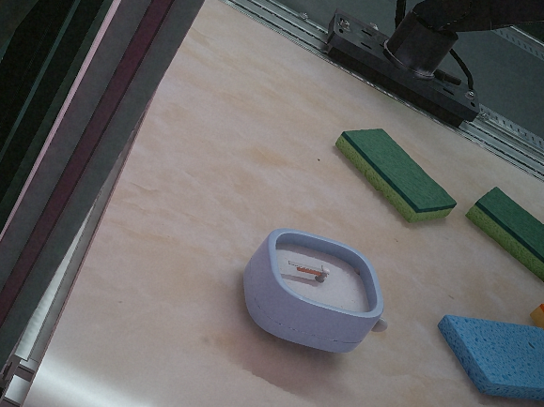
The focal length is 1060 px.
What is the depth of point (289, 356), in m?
0.753
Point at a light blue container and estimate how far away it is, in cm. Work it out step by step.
Location: (285, 302)
Opposite edges: (243, 271), (383, 310)
Size in the image = sqrt((383 - 243)^2 + (310 - 271)^2) = 145 px
True size ≈ 10.6 cm
Distance from the camera = focal length * true size / size in the image = 1060 * 10.6 / 145 = 77.5 cm
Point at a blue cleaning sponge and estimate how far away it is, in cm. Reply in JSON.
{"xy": [513, 353], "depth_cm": 87.8}
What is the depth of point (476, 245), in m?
1.035
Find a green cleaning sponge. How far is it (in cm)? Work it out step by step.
Location: (399, 176)
Opposite edges: (350, 130), (438, 218)
Size in the image = sqrt((438 - 350)^2 + (218 - 130)^2) = 124 px
True size ≈ 12.2 cm
Distance from the camera = focal length * true size / size in the image = 1060 * 12.2 / 124 = 104.3 cm
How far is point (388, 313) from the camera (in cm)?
86.1
